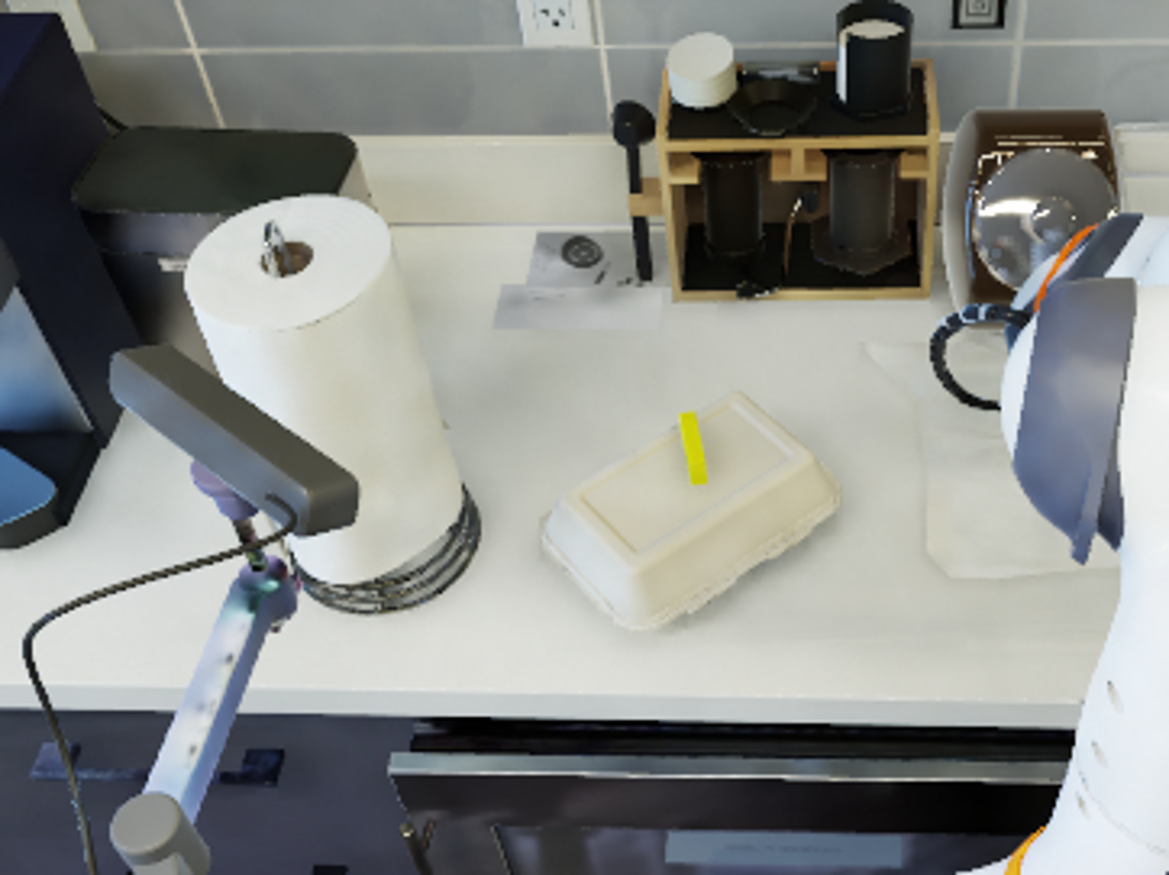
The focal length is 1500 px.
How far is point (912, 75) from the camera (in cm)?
140.6
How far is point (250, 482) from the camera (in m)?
0.744
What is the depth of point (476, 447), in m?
1.383
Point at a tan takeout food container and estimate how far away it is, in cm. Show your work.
Pixel: (602, 544)
Edges: (578, 585), (797, 439)
Span in the image = √((797 − 578)² + (585 − 439)²) = 263 px
Actual span ≈ 22.0 cm
Distance from the camera = focal length × actual span ÷ span in the image = 1500 × 22.0 ÷ 263 = 125.5 cm
